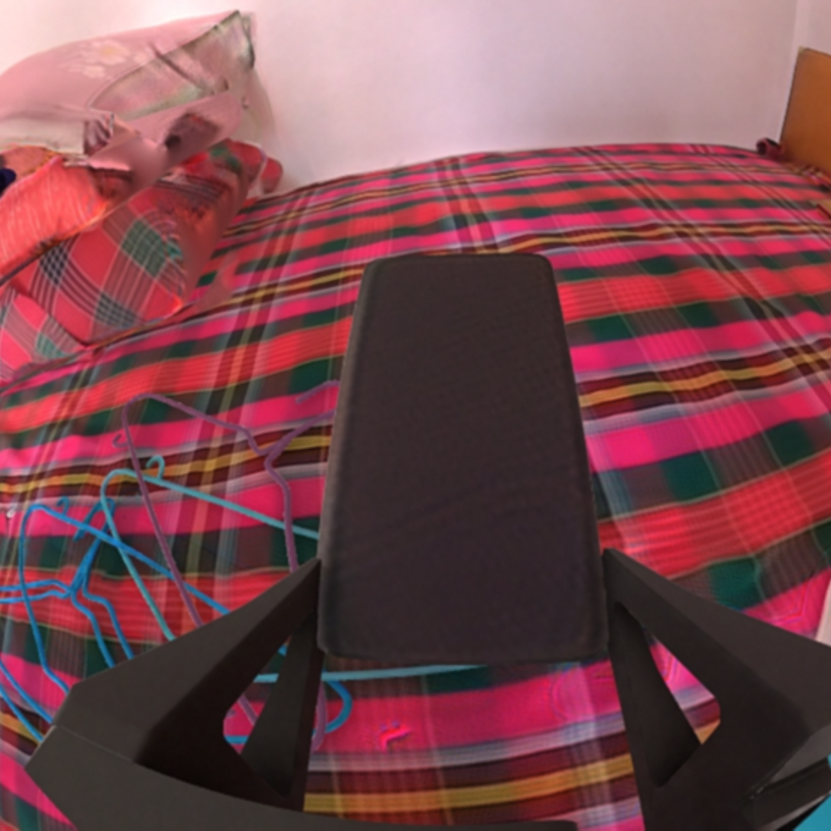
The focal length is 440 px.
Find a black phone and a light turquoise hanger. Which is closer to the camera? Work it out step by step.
Black phone: at (429, 507), depth ≈ 11.4 cm
Light turquoise hanger: at (383, 673), depth ≈ 22.8 cm
Comparison: 11.4 < 22.8
Closer to the camera: black phone
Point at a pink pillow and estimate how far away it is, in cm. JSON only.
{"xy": [91, 111], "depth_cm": 29.1}
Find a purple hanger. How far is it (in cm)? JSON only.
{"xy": [267, 463], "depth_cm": 33.3}
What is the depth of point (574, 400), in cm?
13.2
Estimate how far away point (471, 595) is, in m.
0.10
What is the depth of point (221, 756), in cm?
4.6
